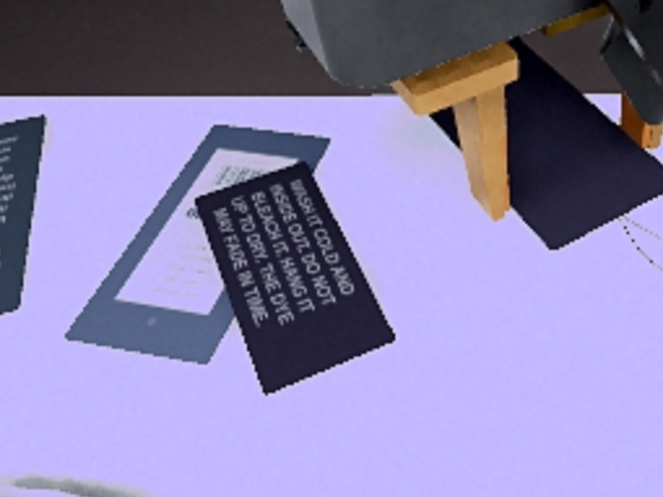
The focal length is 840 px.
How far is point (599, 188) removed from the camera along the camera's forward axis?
0.239 meters

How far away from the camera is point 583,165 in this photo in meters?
0.247

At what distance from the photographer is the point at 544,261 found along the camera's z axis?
0.311 meters

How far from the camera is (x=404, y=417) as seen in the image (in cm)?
28.2

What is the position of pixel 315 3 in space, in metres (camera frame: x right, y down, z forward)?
(-0.002, -0.047, 0.163)

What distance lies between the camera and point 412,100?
18.6cm

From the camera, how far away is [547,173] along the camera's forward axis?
24.8cm

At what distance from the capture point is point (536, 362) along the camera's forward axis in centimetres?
28.3

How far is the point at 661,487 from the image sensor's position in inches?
9.66

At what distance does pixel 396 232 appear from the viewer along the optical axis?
336 mm

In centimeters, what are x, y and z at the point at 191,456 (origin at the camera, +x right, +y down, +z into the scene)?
(-4.2, 6.6, 29.1)
